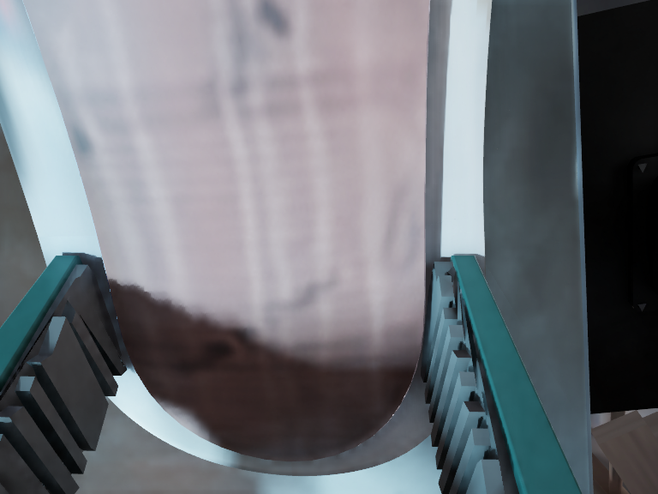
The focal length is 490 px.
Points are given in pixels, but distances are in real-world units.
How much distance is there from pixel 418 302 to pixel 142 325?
0.049 m

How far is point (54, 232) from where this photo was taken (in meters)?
0.084

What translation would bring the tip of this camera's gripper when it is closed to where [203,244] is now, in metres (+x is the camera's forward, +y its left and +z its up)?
(-0.014, 0.009, 0.012)

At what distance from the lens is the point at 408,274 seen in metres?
0.082

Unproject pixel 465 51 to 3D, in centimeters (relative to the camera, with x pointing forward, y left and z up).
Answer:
(7.1, -2.0, 2.9)

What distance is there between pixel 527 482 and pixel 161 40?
2.68 inches

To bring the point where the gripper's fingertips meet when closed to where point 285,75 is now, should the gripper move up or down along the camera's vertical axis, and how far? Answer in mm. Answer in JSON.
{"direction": "up", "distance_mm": 34}

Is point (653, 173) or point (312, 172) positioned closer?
point (312, 172)

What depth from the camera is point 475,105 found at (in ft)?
0.246

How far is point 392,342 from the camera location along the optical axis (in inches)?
3.43

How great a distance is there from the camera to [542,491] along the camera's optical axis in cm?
5.3

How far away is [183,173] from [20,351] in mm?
34

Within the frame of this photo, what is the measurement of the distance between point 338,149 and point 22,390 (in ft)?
0.177

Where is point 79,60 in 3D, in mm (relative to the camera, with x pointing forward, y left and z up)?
(63, 32, 24)

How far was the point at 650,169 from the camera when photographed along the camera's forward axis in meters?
0.494

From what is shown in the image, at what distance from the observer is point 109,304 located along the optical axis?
3.59 inches

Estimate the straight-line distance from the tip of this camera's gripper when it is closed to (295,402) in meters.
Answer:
0.019

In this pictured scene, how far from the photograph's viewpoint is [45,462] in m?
0.069

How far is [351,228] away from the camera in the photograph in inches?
3.03

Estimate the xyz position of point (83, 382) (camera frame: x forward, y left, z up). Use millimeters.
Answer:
(79, 40, -22)

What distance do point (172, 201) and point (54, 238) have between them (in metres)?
0.027

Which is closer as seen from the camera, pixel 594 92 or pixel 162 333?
pixel 162 333

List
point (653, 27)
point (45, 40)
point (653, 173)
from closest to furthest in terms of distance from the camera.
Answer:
point (45, 40), point (653, 27), point (653, 173)

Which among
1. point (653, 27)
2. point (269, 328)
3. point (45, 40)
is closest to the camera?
point (45, 40)

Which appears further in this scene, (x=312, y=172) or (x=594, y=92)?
(x=594, y=92)

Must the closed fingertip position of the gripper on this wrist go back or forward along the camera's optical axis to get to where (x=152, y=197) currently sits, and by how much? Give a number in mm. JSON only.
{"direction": "back", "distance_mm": 18}
